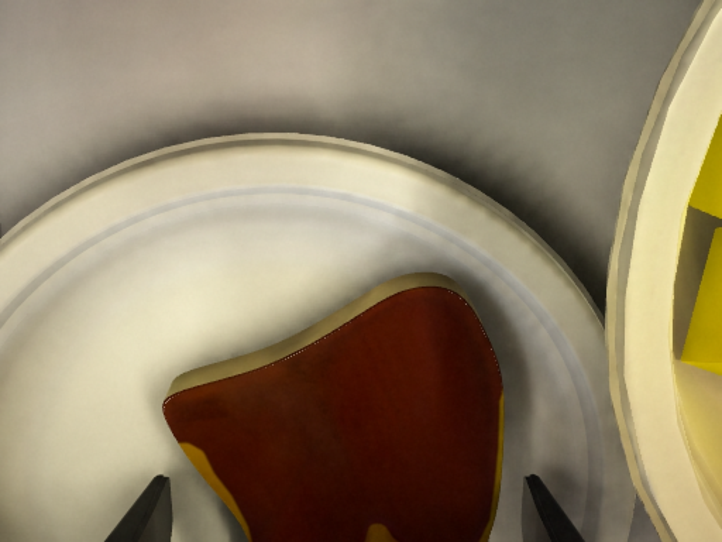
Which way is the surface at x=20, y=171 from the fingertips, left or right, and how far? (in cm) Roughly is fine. Left by 6 centimetres
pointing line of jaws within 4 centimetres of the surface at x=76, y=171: No
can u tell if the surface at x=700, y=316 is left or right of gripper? Right
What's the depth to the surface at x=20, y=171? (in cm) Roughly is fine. 16 centimetres
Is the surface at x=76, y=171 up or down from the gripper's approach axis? Up
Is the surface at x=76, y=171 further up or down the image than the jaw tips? Up
